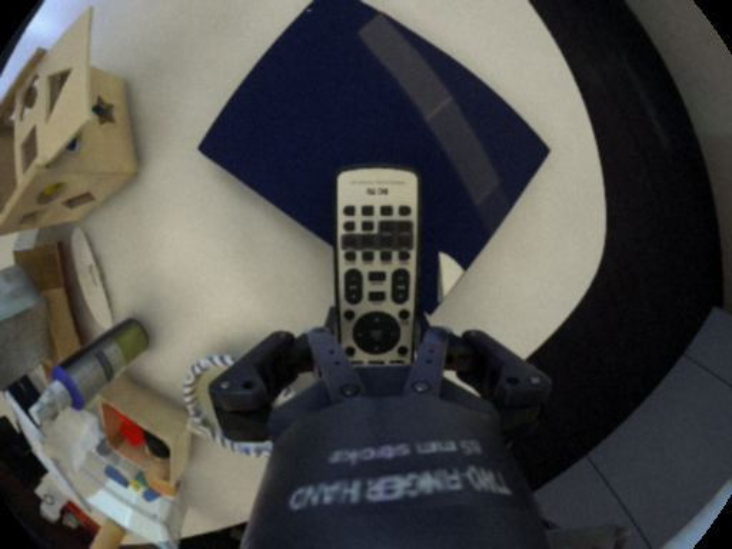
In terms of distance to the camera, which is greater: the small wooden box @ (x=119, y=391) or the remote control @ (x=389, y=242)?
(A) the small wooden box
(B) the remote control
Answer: (A) the small wooden box
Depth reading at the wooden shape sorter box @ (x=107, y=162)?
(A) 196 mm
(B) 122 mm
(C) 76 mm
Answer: (A) 196 mm
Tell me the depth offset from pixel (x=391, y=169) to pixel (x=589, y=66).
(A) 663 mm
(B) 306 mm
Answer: (A) 663 mm
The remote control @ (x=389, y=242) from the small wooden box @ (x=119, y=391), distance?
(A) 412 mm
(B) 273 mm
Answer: (A) 412 mm
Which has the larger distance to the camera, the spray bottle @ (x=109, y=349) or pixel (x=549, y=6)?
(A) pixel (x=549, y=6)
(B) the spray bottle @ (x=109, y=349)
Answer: (A) pixel (x=549, y=6)
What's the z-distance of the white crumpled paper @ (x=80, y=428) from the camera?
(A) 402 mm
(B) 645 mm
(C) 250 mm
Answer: (C) 250 mm
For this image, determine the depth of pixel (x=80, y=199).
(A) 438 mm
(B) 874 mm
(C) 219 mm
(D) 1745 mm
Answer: (C) 219 mm
